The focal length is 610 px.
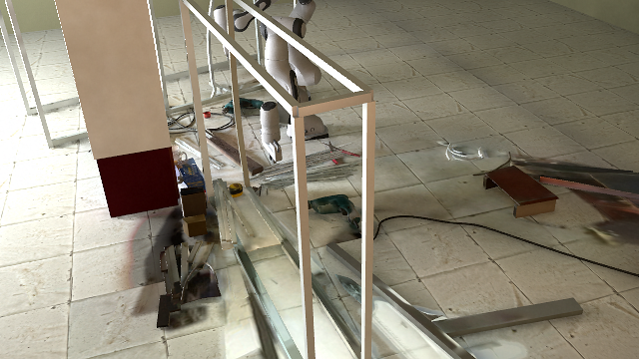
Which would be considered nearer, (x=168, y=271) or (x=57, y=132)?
(x=168, y=271)

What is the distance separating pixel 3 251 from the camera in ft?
8.021

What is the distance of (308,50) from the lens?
1648mm

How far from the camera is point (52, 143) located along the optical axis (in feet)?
10.577

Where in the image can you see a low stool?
(513, 180)

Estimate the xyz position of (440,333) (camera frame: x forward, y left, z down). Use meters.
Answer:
(1.943, -0.389, 0.495)

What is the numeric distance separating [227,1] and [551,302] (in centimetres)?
162.1

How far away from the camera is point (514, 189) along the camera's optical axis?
258.5cm

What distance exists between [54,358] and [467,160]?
2002mm

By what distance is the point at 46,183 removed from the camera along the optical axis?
9.526 feet

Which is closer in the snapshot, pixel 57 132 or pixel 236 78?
pixel 236 78

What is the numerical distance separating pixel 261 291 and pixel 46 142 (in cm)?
175.4

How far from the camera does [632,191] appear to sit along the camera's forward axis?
8.582 ft

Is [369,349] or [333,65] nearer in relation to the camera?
[333,65]

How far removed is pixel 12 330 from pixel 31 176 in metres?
1.124

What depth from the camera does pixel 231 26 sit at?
239.8cm

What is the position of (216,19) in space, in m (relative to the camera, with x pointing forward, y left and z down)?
(3.381, 0.577, -0.895)

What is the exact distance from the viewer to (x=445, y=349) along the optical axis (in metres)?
1.908
